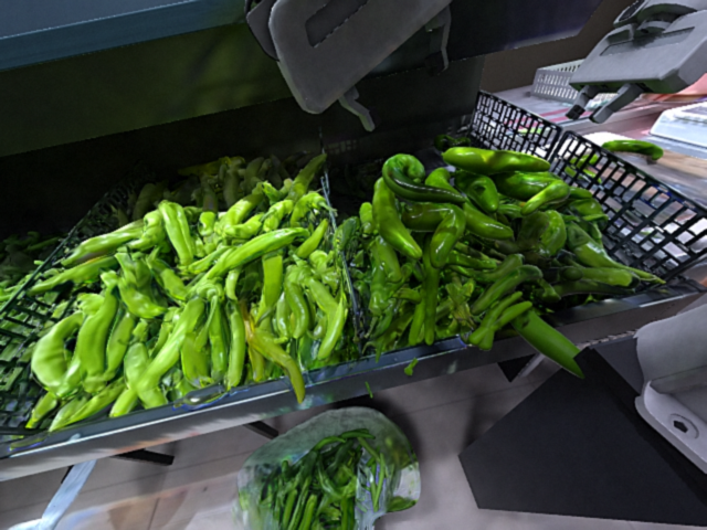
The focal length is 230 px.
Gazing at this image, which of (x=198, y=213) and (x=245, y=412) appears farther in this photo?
(x=198, y=213)

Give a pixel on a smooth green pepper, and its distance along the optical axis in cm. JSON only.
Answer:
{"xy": [646, 149], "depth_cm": 71.6}

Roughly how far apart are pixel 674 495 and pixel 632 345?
131 millimetres

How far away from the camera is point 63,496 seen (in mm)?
624

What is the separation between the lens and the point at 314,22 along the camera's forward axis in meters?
0.185

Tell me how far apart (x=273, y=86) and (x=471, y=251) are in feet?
1.530

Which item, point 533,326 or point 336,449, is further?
point 336,449

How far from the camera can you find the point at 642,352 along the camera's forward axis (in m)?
0.225

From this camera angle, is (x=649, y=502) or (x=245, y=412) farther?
(x=245, y=412)

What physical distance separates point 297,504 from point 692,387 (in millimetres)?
912

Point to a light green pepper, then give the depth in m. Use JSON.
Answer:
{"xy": [261, 343], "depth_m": 0.416}

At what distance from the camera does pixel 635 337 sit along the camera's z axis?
0.242 metres

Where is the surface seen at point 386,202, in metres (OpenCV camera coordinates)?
(0.053, -0.101, 0.376)

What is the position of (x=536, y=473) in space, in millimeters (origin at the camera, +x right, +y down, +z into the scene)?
(323, 368, 410)

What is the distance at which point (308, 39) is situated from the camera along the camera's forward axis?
0.189m

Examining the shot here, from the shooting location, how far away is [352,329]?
1.581ft

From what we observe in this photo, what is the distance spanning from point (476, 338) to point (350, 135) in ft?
2.611

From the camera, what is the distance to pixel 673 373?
19.1cm

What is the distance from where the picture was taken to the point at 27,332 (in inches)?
16.76
